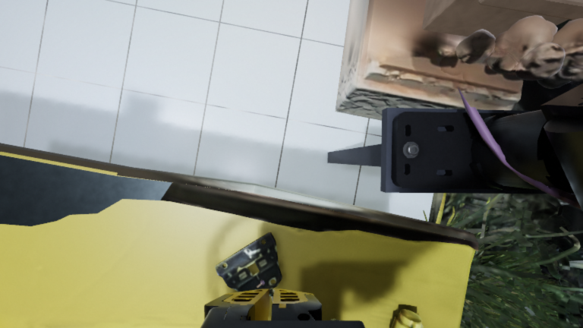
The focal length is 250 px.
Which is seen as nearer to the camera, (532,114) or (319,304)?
(319,304)

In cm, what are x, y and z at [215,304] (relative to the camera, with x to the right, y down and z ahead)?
(-3.9, 7.2, 12.6)

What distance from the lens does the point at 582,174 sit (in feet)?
0.416

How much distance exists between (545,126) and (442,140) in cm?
7.9

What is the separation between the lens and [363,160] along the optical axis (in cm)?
54.7

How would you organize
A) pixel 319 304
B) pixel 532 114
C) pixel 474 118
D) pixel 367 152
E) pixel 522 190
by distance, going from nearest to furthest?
1. pixel 319 304
2. pixel 532 114
3. pixel 474 118
4. pixel 522 190
5. pixel 367 152

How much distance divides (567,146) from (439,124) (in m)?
0.099

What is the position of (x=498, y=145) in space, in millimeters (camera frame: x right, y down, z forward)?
(164, -15, 195)

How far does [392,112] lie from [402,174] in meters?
0.058

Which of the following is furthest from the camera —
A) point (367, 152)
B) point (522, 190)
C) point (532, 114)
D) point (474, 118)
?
point (367, 152)

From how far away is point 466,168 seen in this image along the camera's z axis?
225mm

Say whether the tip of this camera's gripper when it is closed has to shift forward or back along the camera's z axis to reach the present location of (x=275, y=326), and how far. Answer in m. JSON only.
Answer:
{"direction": "back", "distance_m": 0.082}

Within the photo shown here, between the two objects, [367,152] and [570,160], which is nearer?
[570,160]

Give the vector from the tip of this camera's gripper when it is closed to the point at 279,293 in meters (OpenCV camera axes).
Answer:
(0.007, -0.016, -0.024)

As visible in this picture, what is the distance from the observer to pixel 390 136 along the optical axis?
231mm

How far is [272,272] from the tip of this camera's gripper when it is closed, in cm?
5.5

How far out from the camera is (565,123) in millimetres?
136

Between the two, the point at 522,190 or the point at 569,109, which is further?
the point at 522,190

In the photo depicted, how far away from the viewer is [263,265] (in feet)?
0.782

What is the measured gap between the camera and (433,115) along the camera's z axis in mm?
223

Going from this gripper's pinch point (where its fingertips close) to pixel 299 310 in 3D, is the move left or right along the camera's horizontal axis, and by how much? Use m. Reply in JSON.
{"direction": "right", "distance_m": 0.018}

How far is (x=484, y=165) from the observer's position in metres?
0.212

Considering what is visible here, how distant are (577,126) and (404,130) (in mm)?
107

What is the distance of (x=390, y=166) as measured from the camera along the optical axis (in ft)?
0.761

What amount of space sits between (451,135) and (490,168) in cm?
4.1

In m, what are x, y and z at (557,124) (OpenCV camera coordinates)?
(0.150, -0.022, 0.139)

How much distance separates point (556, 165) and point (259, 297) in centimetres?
21.0
